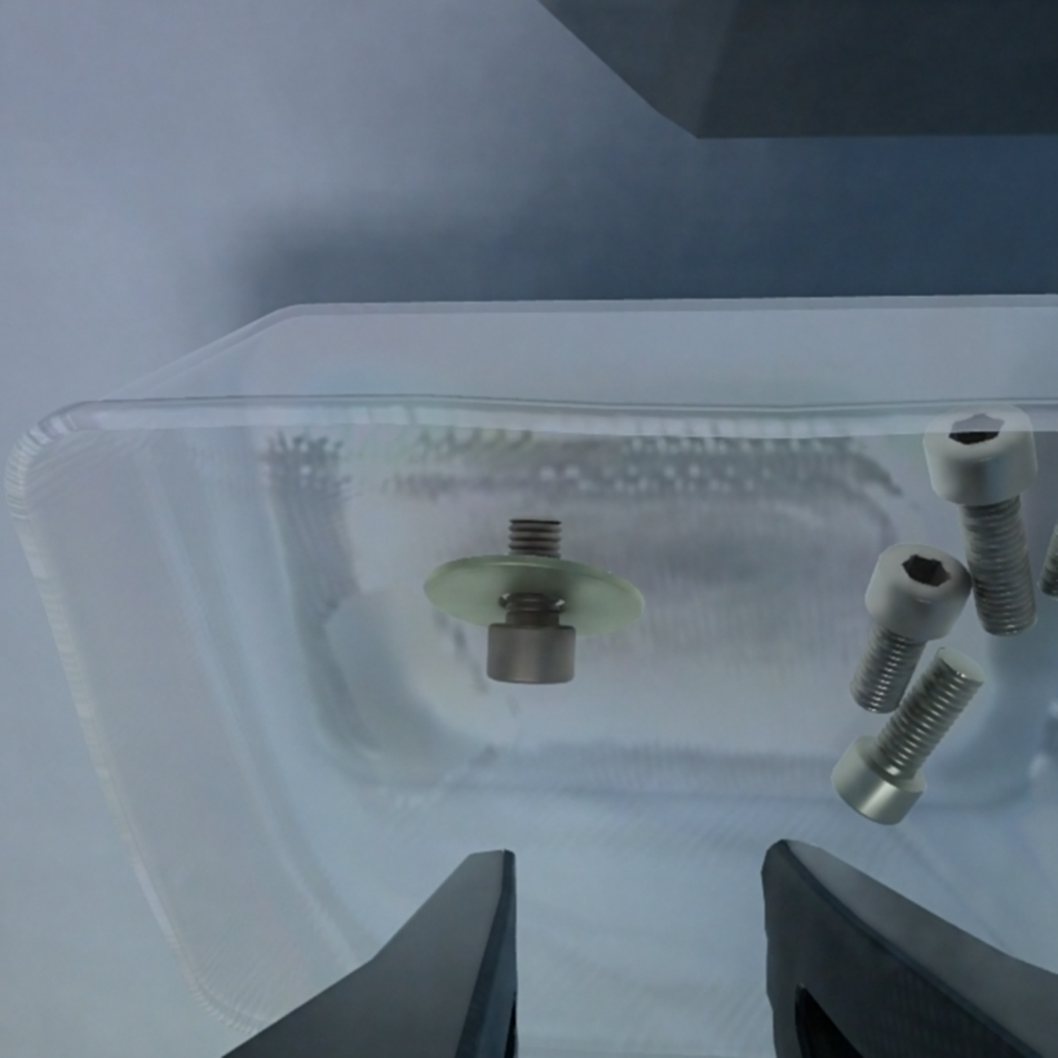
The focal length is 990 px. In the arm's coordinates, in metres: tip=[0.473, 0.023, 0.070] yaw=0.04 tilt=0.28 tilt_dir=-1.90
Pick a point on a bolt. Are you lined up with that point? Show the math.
Bolt: at (535, 652)
Going straight down, the gripper lands at: (642, 581)
Error right in the picture ≈ -0.015 m
Error up in the picture ≈ 0.001 m
Picture right, in the arm's axes = (cos(yaw), sin(yaw)) = (cos(0.04), sin(0.04)) = (0.999, 0.040)
Picture up, in the arm's axes = (-sin(yaw), cos(yaw)) = (-0.040, 0.999)
Move = error right × picture right + error up × picture up = -0.015 × (0.999, 0.040) + 0.001 × (-0.040, 0.999) = (-0.015, 0.000) m
Goal = tip + move = (0.473, 0.023) + (-0.015, 0.000) = (0.458, 0.023) m
Distance to move = √((-0.015)² + 0.000²) = 0.015 m
Lined up (within 0.02 m)? 0.015 < 0.02, so yes
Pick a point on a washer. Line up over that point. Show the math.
Washer: at (458, 583)
Going straight down, the gripper lands at: (642, 581)
Error right in the picture ≈ -0.027 m
Error up in the picture ≈ 0.008 m
Picture right, in the arm's axes = (cos(yaw), sin(yaw)) = (cos(0.04), sin(0.04)) = (0.999, 0.040)
Picture up, in the arm's axes = (-sin(yaw), cos(yaw)) = (-0.040, 0.999)
Move = error right × picture right + error up × picture up = -0.027 × (0.999, 0.040) + 0.008 × (-0.040, 0.999) = (-0.027, 0.007) m
Goal = tip + move = (0.473, 0.023) + (-0.027, 0.007) = (0.446, 0.030) m
Distance to move = √((-0.027)² + 0.007²) = 0.028 m
Lined up before moving (within 0.02 m)? 0.028 ≥ 0.02, so no
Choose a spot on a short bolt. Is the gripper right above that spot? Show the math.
Short bolt: at (909, 588)
Going straight down, the gripper lands at: (642, 581)
Error right in the picture ≈ 0.035 m
Error up in the picture ≈ 0.010 m
Picture right, in the arm's axes = (cos(yaw), sin(yaw)) = (cos(0.04), sin(0.04)) = (0.999, 0.040)
Picture up, in the arm's axes = (-sin(yaw), cos(yaw)) = (-0.040, 0.999)
Move = error right × picture right + error up × picture up = 0.035 × (0.999, 0.040) + 0.010 × (-0.040, 0.999) = (0.035, 0.011) m
Goal = tip + move = (0.473, 0.023) + (0.035, 0.011) = (0.508, 0.034) m
Distance to move = √(0.035² + 0.011²) = 0.037 m
Lined up (within 0.02 m)? 0.037 ≥ 0.02, so no
